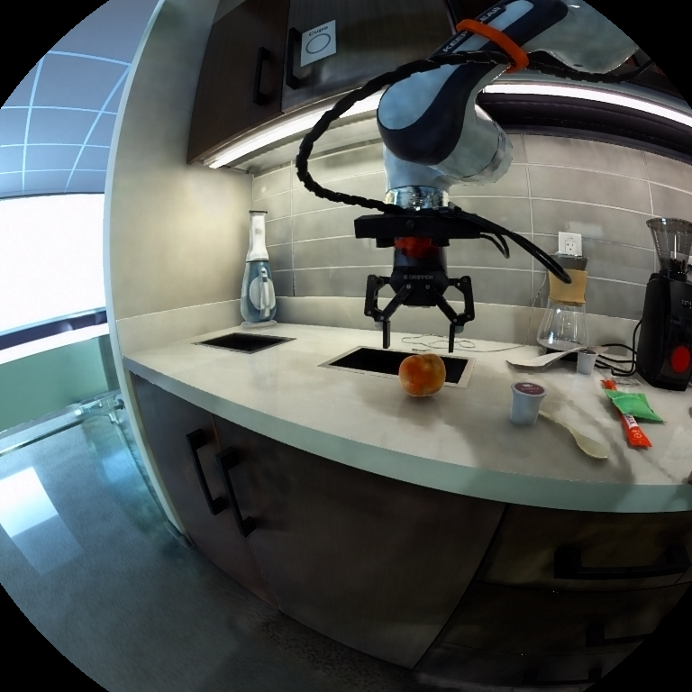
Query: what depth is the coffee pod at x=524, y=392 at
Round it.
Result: 0.30 metres
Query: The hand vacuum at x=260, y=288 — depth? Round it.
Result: 0.97 metres
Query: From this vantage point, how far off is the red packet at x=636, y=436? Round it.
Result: 0.22 metres
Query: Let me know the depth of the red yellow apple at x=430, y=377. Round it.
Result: 0.38 metres
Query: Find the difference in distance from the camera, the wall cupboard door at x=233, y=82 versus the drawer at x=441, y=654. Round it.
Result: 0.22 metres
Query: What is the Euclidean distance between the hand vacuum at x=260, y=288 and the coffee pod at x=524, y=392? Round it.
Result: 0.88 metres
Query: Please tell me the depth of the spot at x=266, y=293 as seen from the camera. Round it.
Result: 0.97 metres
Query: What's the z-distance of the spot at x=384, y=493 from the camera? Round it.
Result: 0.32 metres
